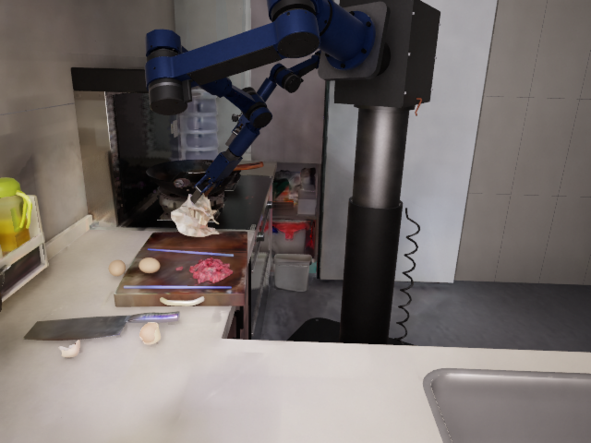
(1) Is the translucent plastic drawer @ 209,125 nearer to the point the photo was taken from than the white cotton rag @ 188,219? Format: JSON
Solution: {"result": false}
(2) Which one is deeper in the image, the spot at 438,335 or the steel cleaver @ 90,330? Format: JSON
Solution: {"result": "spot at 438,335"}
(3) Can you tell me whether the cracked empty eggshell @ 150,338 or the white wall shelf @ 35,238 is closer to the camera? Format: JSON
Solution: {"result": "cracked empty eggshell"}
